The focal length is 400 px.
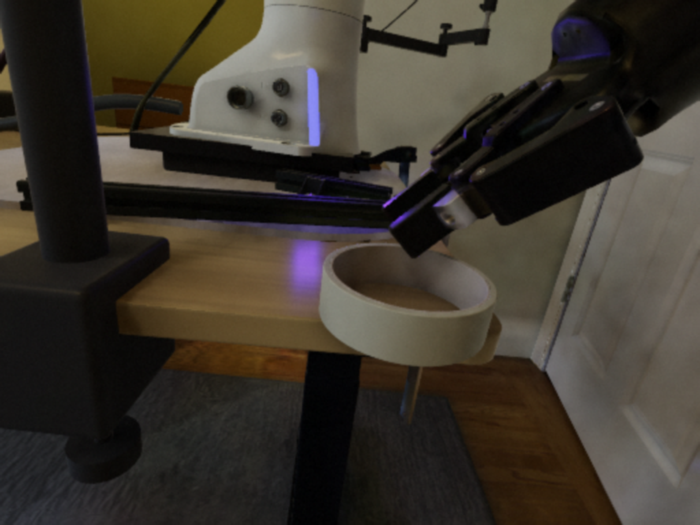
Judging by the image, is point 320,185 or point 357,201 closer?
point 357,201

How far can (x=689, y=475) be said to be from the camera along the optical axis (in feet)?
2.578

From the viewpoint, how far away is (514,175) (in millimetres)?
167

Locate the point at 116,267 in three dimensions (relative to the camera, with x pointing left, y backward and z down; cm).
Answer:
(11.2, -19.4, 0.2)

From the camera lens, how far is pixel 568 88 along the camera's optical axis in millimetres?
188

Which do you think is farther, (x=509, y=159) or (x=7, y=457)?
(x=7, y=457)

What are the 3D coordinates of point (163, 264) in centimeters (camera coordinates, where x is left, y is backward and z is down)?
(10.9, -23.5, 0.1)

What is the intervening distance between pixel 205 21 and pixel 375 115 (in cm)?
90.2

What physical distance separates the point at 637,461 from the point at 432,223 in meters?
1.080

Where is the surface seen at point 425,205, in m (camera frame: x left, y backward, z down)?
(-0.038, -0.202, -0.028)

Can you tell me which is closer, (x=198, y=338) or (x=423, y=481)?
(x=198, y=338)

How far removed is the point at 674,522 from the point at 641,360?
1.122 ft

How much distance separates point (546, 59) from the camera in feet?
4.027

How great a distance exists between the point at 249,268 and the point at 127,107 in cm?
35.5

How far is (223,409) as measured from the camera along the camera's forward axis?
1.162 meters

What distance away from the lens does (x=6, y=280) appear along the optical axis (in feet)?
0.558

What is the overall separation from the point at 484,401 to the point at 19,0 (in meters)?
1.433

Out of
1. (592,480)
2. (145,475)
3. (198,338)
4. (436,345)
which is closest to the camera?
(436,345)

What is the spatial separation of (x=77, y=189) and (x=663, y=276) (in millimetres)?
1158

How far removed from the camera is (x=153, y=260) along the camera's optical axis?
0.733 ft

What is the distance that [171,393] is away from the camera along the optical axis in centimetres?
119.9

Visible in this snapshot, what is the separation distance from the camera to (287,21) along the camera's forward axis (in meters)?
0.409

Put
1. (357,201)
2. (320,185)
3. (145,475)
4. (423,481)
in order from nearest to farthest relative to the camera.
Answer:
(357,201), (320,185), (145,475), (423,481)
